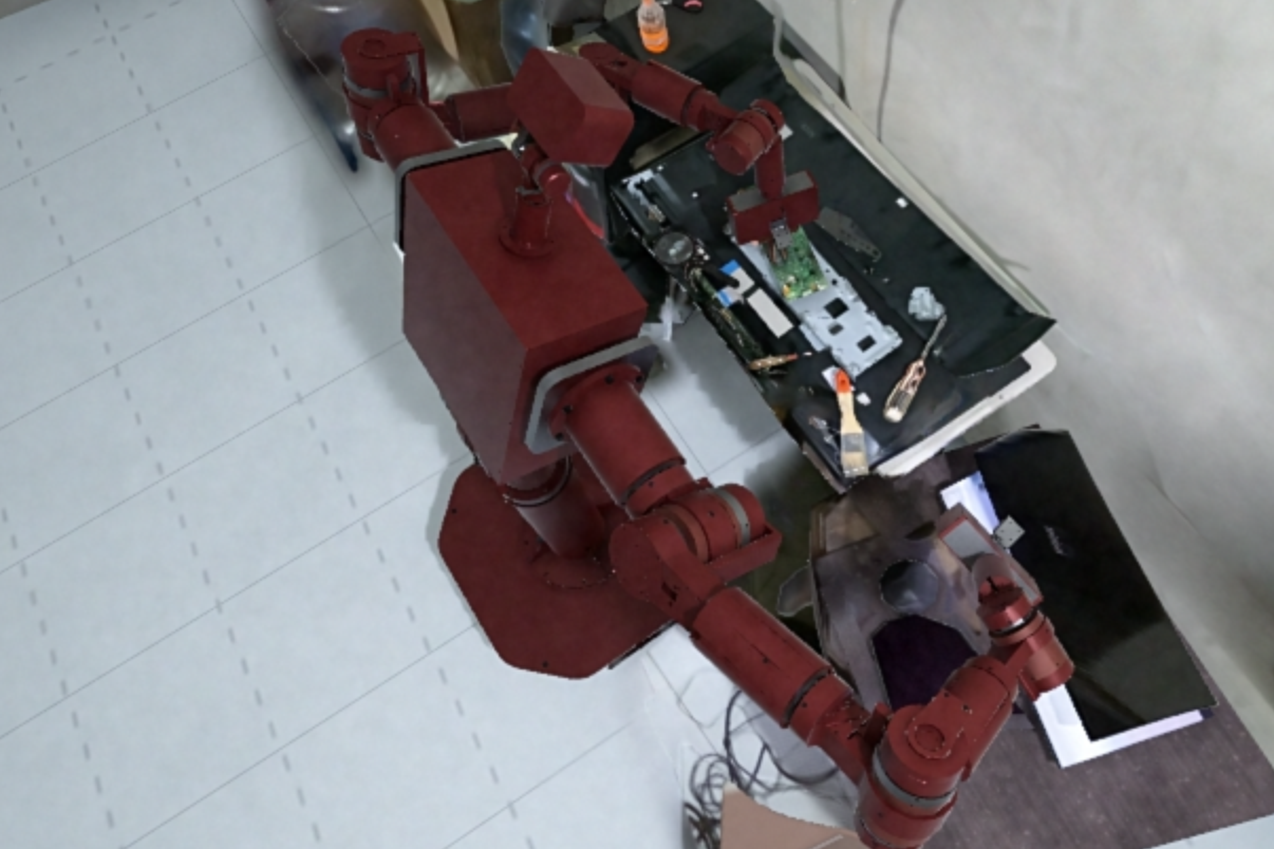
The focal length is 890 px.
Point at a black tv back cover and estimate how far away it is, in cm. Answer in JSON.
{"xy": [869, 197], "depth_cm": 162.4}
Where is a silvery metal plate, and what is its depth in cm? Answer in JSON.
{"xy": [846, 313], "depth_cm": 153.6}
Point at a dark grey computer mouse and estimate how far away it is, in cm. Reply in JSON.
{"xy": [915, 594], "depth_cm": 149.9}
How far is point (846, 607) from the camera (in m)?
1.527
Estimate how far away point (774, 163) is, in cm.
134.0
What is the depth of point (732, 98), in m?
1.690
